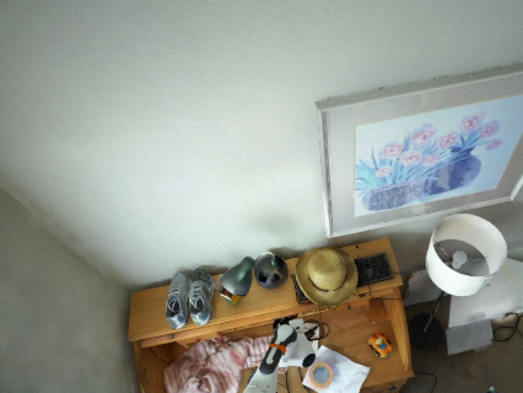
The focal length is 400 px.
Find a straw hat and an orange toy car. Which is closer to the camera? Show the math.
Straw hat: pixel (337, 284), depth ≈ 177.6 cm
Orange toy car: pixel (381, 342), depth ≈ 206.1 cm
Compare the depths: 177.6 < 206.1
Closer to the camera: straw hat
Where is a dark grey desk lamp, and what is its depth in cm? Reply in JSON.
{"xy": [276, 269], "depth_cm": 184.1}
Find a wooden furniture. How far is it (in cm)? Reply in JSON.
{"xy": [210, 330], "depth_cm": 185.0}
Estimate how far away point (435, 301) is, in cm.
294.0
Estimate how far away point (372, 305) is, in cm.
220.7
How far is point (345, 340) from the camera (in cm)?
213.1
